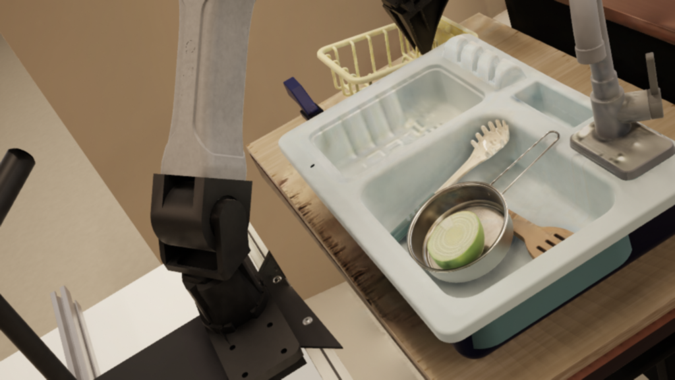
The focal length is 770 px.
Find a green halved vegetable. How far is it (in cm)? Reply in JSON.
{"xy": [460, 245], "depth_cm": 67.5}
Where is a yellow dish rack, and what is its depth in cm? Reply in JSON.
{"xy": [351, 78], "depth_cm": 95.5}
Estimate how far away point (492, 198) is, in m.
0.724
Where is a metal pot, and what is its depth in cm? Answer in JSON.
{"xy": [438, 210], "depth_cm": 75.0}
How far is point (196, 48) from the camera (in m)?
0.685
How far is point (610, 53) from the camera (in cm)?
63.5
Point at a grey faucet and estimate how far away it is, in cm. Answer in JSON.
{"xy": [617, 122], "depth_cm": 66.5}
